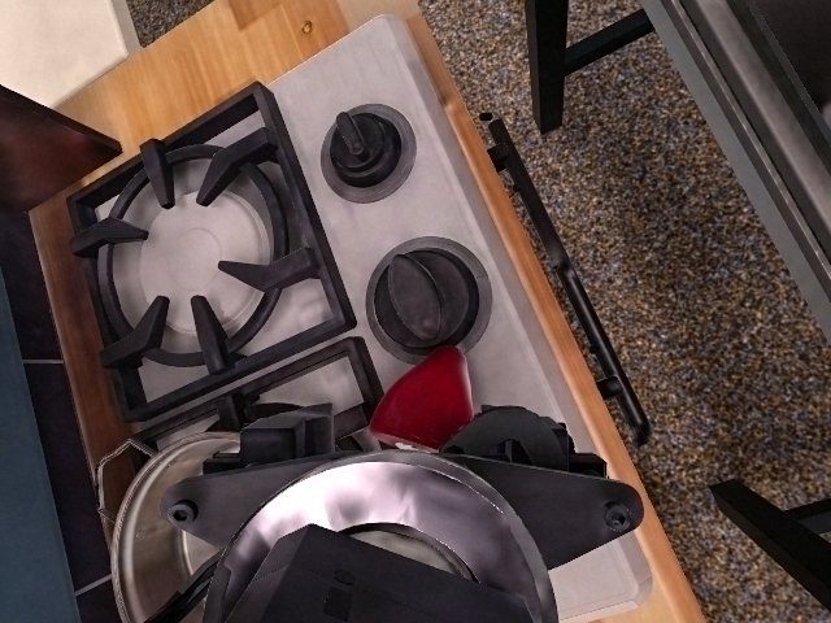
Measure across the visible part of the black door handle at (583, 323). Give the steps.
Physical size ≈ 20.1 cm
Opposite edges: (488, 126), (642, 445)
Apparent size = √((642 - 488)² + (445 - 126)²) = 354 px
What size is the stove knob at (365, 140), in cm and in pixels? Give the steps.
Physical size ≈ 3.3 cm
Opposite edges: (363, 188), (367, 112)
Apparent size = √((367 - 363)² + (188 - 112)²) = 76 px
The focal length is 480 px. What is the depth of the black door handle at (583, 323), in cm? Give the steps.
Depth = focal length · physical size / apparent size = 480 · 20.1 / 354 = 27.3 cm
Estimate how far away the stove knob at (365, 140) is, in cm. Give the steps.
Depth = focal length · physical size / apparent size = 480 · 3.3 / 76 = 20.8 cm
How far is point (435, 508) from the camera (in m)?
0.055
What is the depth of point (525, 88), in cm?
76.8
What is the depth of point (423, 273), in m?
0.197
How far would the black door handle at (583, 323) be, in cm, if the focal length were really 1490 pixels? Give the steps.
Depth = focal length · physical size / apparent size = 1490 · 20.1 / 354 = 84.6 cm
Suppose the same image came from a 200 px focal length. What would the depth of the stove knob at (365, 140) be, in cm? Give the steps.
Depth = focal length · physical size / apparent size = 200 · 3.3 / 76 = 8.7 cm
